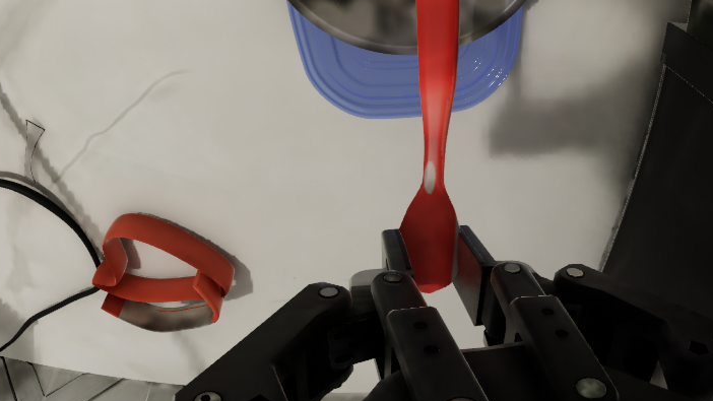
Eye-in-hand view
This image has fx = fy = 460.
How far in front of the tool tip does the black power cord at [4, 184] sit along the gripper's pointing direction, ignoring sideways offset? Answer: approximately 129 millimetres
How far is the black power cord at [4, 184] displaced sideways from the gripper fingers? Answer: 291 millimetres to the left
